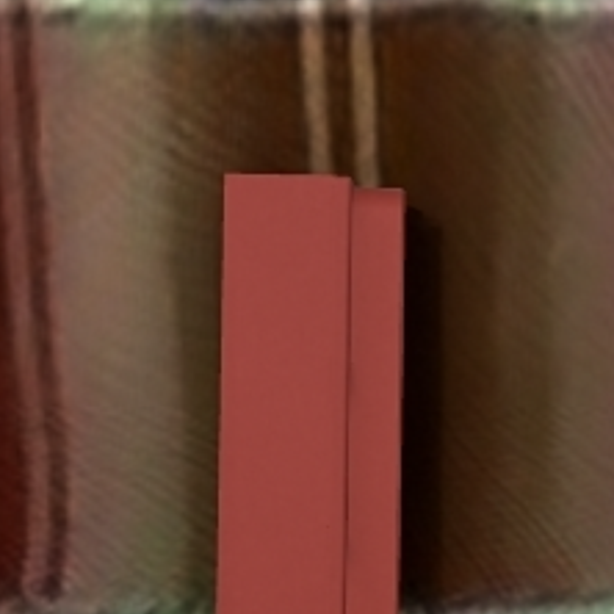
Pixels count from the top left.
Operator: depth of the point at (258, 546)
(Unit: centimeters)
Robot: 15 cm
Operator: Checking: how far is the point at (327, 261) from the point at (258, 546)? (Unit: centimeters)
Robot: 3 cm
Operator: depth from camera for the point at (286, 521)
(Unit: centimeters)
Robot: 15 cm
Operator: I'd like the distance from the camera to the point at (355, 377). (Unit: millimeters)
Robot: 152 mm
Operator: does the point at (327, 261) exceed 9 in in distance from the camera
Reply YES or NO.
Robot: NO
